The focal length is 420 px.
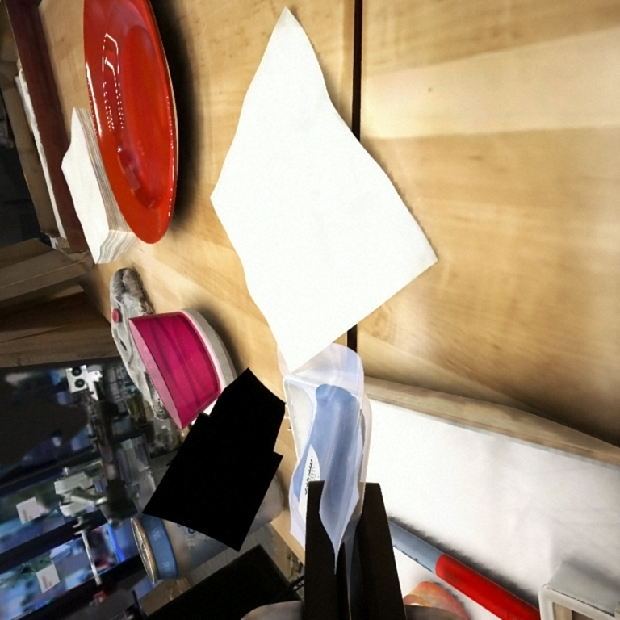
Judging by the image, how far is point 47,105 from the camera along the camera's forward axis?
29.89 inches

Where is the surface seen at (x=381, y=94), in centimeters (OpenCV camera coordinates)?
(3.3, -10.0, 19.4)

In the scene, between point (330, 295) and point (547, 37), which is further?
point (330, 295)

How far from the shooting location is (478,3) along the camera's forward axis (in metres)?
0.150

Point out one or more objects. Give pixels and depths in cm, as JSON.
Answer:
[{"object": "plastic packet", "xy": [320, 456], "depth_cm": 12.6}, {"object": "pink bowl", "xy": [181, 349], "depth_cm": 36.8}, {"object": "marker", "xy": [426, 556], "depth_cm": 22.6}, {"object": "red plate", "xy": [125, 117], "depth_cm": 48.6}, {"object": "white paper sheet", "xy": [285, 236], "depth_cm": 27.9}]

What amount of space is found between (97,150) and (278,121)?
0.393 m

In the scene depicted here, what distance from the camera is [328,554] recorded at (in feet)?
0.247

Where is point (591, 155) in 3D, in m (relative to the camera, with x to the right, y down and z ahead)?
(0.090, -0.050, 0.134)

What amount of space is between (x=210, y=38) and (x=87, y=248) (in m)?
0.671

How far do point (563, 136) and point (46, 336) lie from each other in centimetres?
101.0

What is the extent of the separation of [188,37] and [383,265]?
0.257 m

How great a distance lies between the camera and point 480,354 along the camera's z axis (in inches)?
7.27

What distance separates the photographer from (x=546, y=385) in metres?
0.164

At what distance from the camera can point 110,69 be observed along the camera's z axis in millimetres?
465

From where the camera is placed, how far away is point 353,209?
0.223 m

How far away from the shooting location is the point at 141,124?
443 millimetres

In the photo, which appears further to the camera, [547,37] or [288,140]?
[288,140]

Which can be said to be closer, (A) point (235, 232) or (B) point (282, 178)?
(B) point (282, 178)
